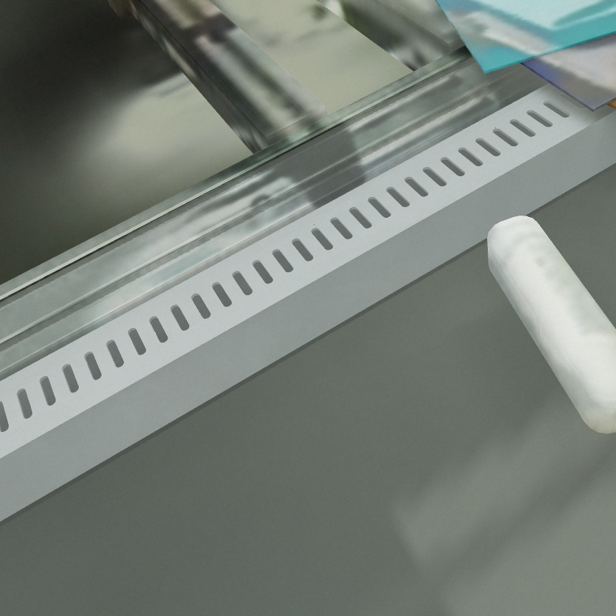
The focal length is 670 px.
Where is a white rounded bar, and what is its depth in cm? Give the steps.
Pixel: (581, 355)
Endpoints: (535, 343), (597, 304)
Size in the image = √((597 - 535)² + (343 - 304)²) = 73 px
Real size ≈ 2.7 cm
Depth = focal length · real size / size in the image = 670 · 2.7 / 73 = 24.8 cm
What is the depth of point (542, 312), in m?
0.243
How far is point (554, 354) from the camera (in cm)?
24.0
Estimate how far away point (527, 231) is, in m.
0.266
